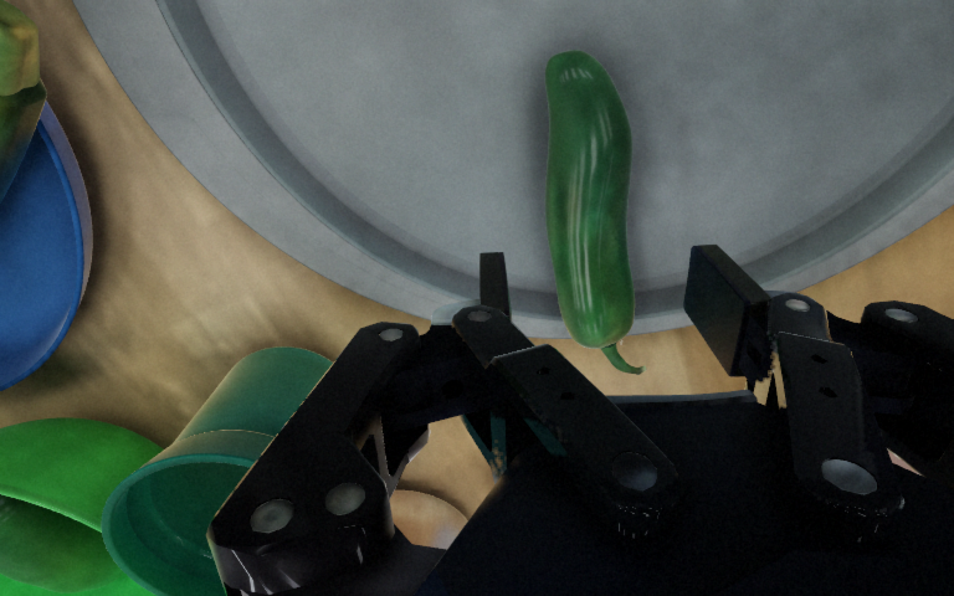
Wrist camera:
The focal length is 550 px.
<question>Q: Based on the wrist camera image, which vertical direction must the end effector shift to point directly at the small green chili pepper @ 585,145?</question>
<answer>up</answer>
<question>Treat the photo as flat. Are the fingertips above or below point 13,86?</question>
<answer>below</answer>
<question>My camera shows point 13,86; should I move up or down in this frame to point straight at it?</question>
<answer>up</answer>
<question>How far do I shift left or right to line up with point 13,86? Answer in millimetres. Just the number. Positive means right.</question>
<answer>-163</answer>
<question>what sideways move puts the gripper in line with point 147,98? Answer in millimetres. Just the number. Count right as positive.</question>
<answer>-146</answer>
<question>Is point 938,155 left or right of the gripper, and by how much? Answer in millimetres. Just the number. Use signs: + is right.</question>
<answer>136</answer>
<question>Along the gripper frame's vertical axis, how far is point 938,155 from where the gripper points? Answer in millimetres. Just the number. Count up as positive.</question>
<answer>24</answer>
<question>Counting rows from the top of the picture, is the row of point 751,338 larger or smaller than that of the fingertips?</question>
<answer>larger</answer>
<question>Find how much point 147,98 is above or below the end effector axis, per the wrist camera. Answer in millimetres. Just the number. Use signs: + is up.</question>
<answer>46</answer>
